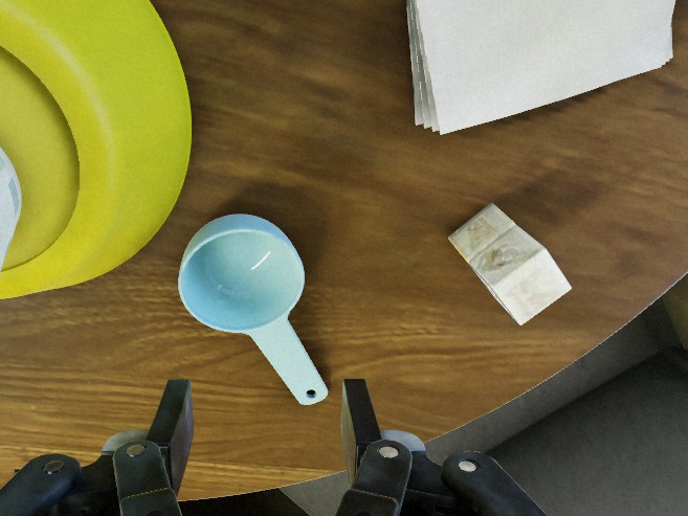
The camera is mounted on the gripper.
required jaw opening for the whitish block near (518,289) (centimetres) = 3.3
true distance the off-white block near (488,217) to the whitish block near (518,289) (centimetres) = 5.2
